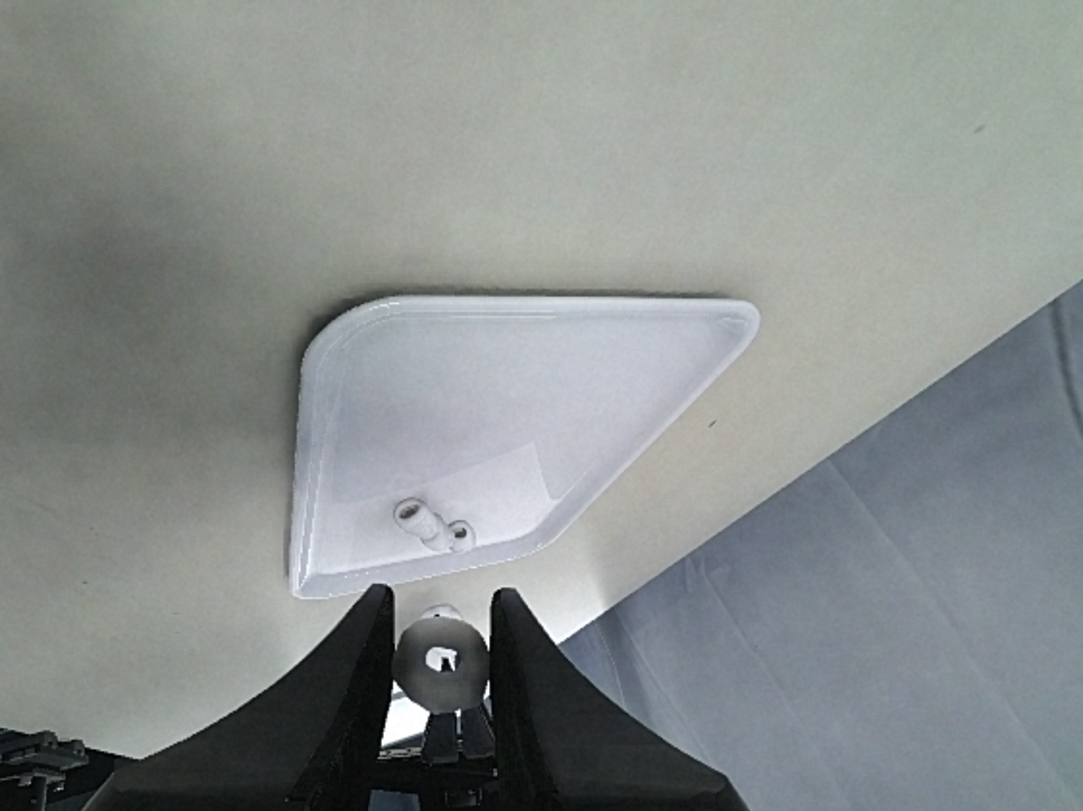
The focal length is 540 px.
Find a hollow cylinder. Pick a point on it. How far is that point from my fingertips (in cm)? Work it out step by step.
Where the fingertips would meet: at (442, 622), depth ≈ 12.2 cm
Hollow cylinder: at (473, 680), depth ≈ 10.9 cm
Ahead = object depth − fingertip depth = 10.9 − 12.2 = -1.3 cm
Right of the fingertips ≈ 0.7 cm
Down from the fingertips ≈ 0.8 cm
Total distance = √(ahead² + right² + down²) = √((-1.3)² + 0.7² + 0.8²) = 1.7 cm
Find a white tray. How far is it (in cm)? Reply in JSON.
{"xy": [525, 372], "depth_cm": 22.0}
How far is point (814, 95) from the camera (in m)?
0.15
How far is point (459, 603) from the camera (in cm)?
54.4
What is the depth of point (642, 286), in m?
0.20
